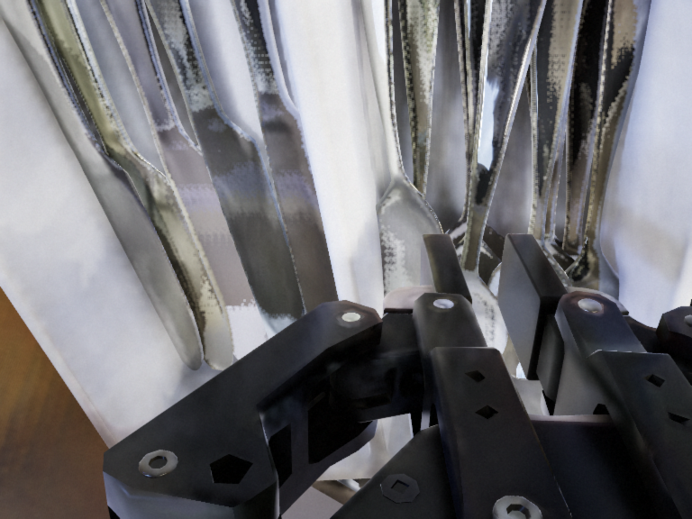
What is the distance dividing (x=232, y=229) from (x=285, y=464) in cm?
12.4

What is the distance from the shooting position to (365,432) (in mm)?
124

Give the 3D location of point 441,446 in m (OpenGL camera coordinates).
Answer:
(0.014, -0.027, -0.091)

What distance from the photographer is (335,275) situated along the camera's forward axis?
171 mm

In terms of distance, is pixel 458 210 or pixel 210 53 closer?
pixel 210 53

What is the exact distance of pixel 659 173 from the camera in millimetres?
167

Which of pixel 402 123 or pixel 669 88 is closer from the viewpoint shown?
pixel 669 88

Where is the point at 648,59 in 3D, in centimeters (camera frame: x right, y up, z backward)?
(7.9, 5.2, -16.2)

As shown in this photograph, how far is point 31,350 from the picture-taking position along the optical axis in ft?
0.77

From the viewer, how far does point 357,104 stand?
0.17m

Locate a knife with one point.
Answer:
(237, 150)

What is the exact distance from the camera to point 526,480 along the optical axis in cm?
7.6

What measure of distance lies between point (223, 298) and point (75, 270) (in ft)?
0.19

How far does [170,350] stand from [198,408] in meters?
0.18

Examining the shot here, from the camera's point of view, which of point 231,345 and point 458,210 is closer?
point 458,210

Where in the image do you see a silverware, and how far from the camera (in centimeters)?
(210, 233), 22.2 centimeters

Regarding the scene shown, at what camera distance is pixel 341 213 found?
0.518 feet

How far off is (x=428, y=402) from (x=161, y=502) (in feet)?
0.15

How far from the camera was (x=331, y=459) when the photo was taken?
11.8 centimetres

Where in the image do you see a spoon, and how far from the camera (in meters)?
(550,83), 0.166 meters
